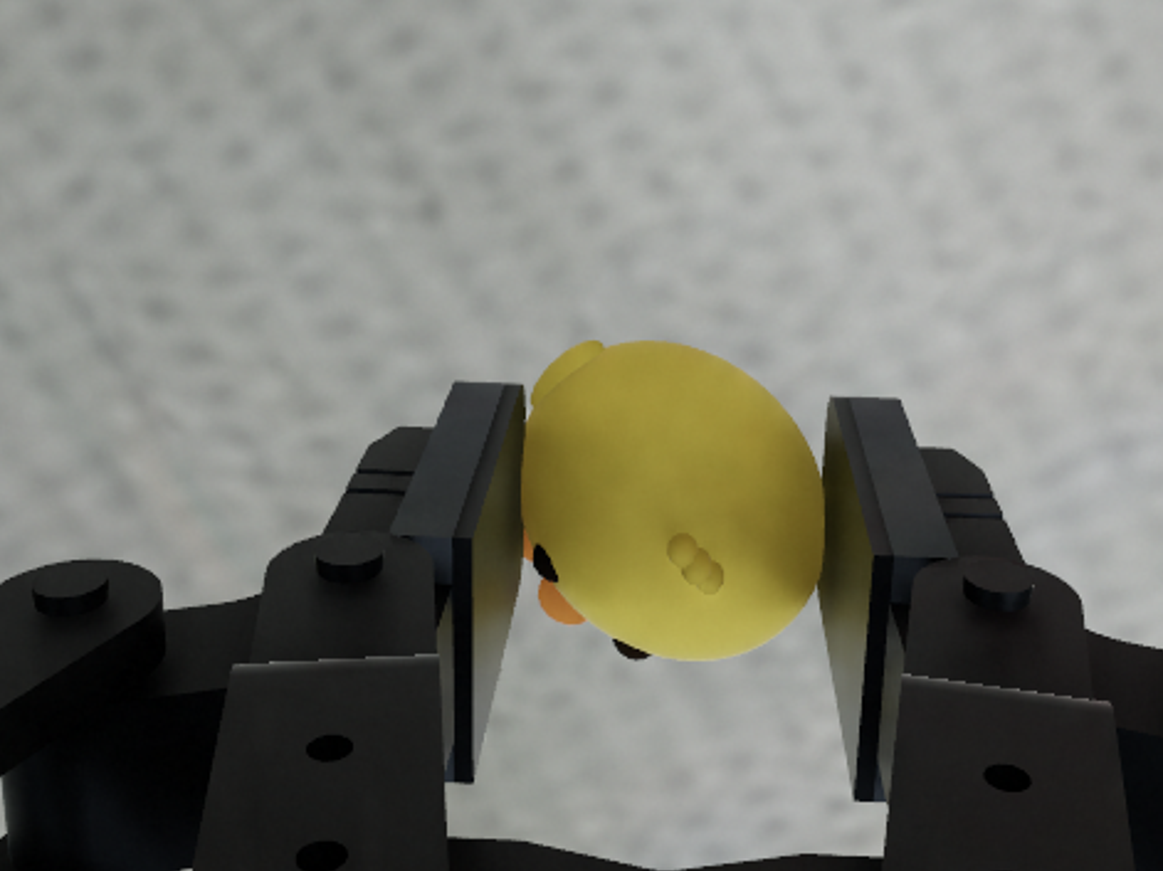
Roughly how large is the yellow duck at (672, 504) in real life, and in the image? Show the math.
Actual size ≈ 3.1 cm
Edge pixels: (672, 343), (672, 658)
Apparent size = 658 − 343 = 315 px
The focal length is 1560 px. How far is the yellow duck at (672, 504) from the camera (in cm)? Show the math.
Distance = focal length × actual size ÷ apparent size = 1560 × 3.1 ÷ 315 = 15.4 cm
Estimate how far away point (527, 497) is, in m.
0.154
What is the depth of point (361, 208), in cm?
24.4
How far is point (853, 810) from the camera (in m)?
0.272
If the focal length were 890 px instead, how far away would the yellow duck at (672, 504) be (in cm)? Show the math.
Distance = focal length × actual size ÷ apparent size = 890 × 3.1 ÷ 315 = 8.8 cm
